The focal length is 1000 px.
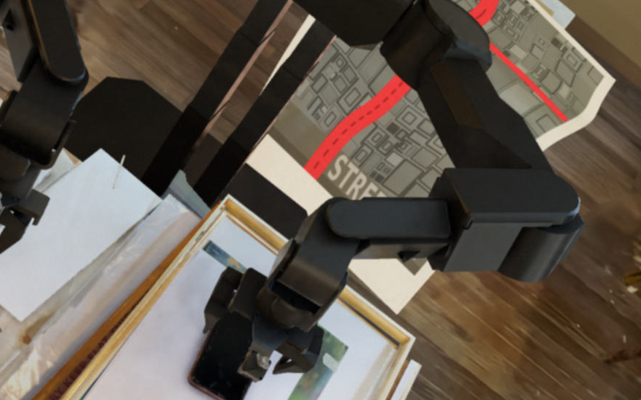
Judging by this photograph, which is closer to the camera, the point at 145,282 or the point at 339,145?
the point at 145,282

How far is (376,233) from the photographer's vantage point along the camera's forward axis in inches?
43.12

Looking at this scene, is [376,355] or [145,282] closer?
[145,282]

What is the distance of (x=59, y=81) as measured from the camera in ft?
3.45

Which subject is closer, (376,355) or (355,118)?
(376,355)

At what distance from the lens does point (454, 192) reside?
3.730ft

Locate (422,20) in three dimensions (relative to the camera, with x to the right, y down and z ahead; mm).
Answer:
(143, -252, 1410)

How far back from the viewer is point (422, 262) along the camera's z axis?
244.9 cm

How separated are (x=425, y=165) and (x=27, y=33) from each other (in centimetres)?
137.7

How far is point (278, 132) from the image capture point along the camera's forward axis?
2501 mm

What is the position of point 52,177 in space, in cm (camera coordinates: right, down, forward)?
(-34.3, -2.9, 127.4)

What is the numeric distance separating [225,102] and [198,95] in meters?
0.08

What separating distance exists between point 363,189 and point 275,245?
3.582ft

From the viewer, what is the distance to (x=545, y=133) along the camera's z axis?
2261mm

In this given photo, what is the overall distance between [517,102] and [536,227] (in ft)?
3.80

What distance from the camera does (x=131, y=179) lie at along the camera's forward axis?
133.3 centimetres

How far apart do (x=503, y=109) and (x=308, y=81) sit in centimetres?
111.3

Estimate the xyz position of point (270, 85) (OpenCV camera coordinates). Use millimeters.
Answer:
(-87, -198, 1721)

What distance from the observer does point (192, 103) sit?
1817mm

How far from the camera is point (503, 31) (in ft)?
7.94

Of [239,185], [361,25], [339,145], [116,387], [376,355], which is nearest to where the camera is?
[116,387]

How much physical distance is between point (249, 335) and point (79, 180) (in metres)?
0.30

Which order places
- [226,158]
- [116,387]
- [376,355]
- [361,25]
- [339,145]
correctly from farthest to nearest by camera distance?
[339,145] > [226,158] > [361,25] > [376,355] > [116,387]
